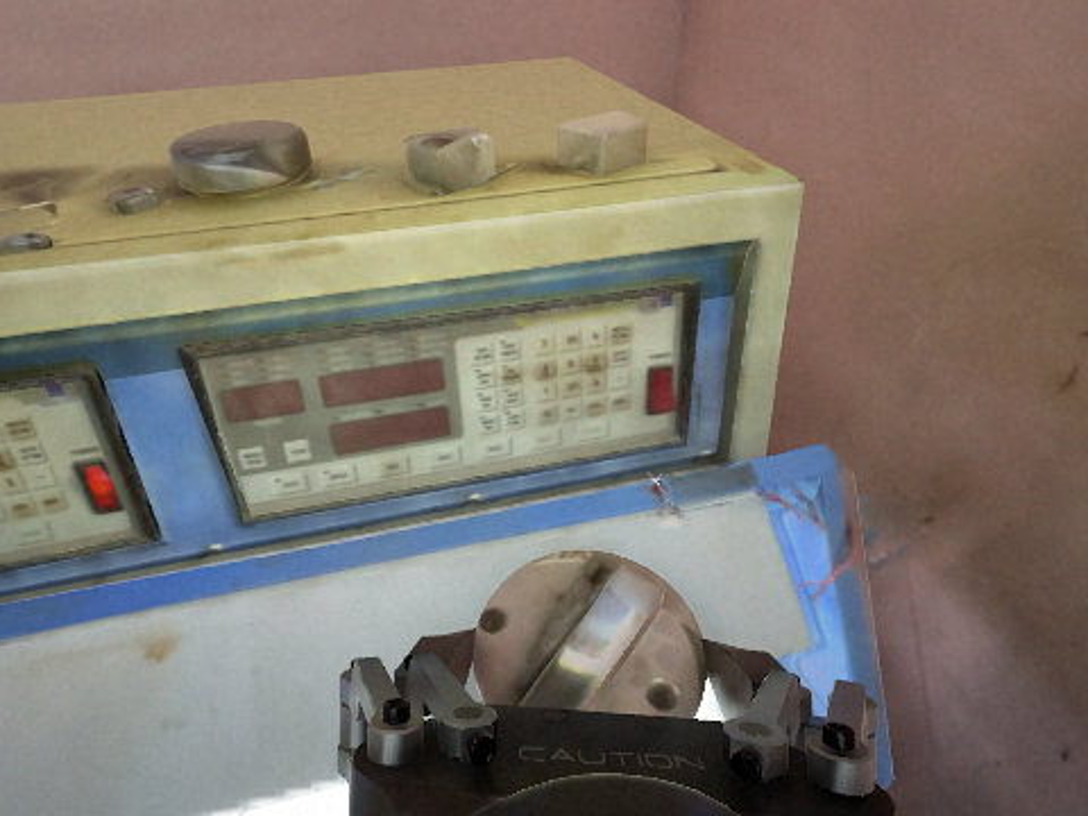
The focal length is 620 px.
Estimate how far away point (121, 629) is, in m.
0.26
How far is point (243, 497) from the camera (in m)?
0.33
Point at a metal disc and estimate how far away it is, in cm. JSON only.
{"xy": [264, 157], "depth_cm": 31.4}
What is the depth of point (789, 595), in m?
0.28
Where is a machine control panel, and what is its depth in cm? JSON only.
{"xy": [425, 409], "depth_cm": 32.8}
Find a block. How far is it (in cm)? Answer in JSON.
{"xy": [592, 143], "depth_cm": 32.0}
